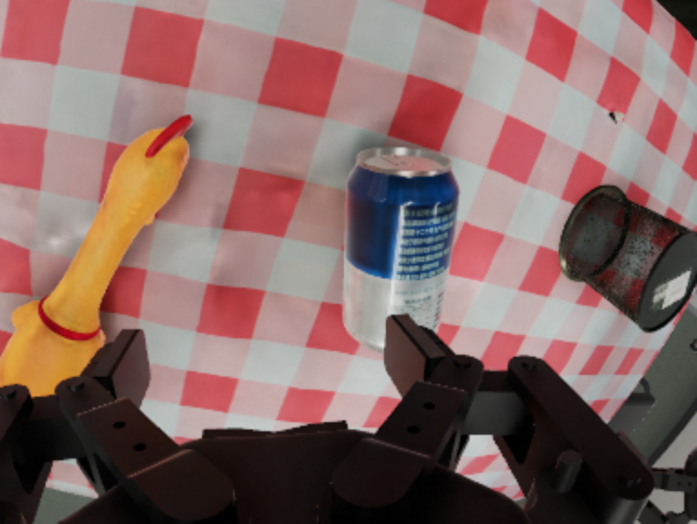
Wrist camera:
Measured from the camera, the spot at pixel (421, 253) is twenty-two centimetres away.
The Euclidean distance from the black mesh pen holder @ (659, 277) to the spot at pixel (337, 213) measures twenty-three centimetres.
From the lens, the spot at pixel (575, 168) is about thirty centimetres away.
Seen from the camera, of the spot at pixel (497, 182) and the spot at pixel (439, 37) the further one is the spot at pixel (497, 182).
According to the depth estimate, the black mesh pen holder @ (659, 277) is twenty-five centimetres from the camera.
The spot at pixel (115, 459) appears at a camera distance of six centimetres.
